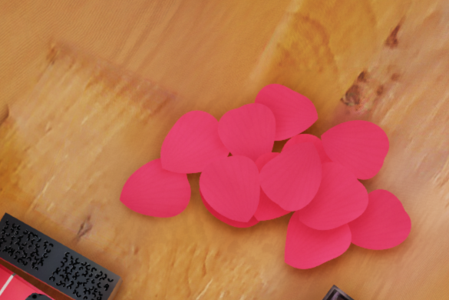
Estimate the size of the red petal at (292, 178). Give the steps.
Real size ≈ 3.6 cm
Edge pixels: (268, 197), (319, 159)
Size in the image = √((319 - 268)² + (197 - 159)²) = 64 px
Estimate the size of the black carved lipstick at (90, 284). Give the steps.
Real size ≈ 3.9 cm
Edge pixels: (52, 263), (113, 297)
Size in the image = √((113 - 52)² + (297 - 263)²) = 70 px
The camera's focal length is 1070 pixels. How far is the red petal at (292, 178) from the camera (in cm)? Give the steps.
Distance from the camera = focal length × real size / size in the image = 1070 × 3.6 / 64 = 60.2 cm
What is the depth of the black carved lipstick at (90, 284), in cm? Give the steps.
Distance from the camera = focal length × real size / size in the image = 1070 × 3.9 / 70 = 59.6 cm
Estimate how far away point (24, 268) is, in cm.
58.9
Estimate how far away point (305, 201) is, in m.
0.607
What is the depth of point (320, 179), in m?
0.610
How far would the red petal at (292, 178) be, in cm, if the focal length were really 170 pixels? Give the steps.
Distance from the camera = focal length × real size / size in the image = 170 × 3.6 / 64 = 9.6 cm
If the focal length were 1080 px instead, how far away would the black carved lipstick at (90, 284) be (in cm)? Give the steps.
Distance from the camera = focal length × real size / size in the image = 1080 × 3.9 / 70 = 60.2 cm
